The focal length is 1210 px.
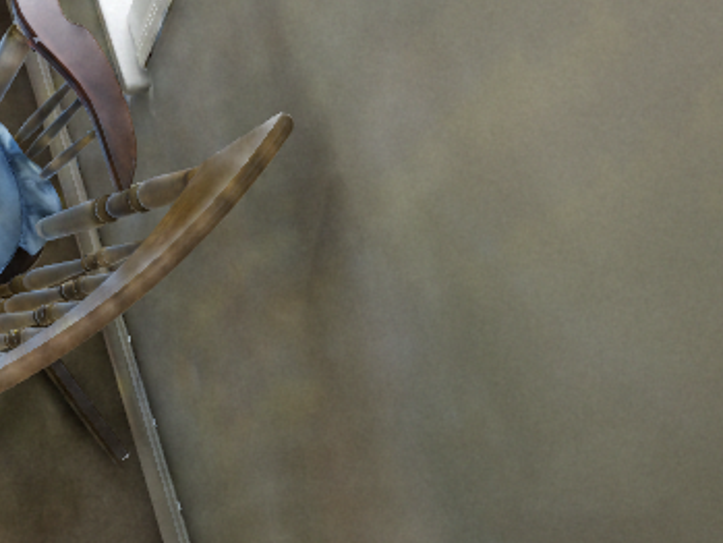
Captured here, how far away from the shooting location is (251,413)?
1504 millimetres

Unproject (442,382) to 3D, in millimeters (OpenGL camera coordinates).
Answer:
(71, -100, -1099)

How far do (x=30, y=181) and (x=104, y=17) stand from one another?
0.25 metres

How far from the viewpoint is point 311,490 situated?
4.545ft

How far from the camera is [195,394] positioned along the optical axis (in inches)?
65.85

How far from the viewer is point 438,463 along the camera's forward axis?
1.13m

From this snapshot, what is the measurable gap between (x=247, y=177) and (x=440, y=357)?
0.25 m

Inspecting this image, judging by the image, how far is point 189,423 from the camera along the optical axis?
5.633 ft

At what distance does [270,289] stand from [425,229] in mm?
353

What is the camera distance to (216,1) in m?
1.38

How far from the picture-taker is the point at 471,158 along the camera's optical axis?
100.4 centimetres

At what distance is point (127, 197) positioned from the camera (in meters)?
1.37

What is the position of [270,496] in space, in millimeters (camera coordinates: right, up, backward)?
(-114, -282, -1498)

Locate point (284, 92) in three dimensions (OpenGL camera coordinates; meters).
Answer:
(-0.081, 0.186, -1.273)

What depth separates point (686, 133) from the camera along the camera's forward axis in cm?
79.9
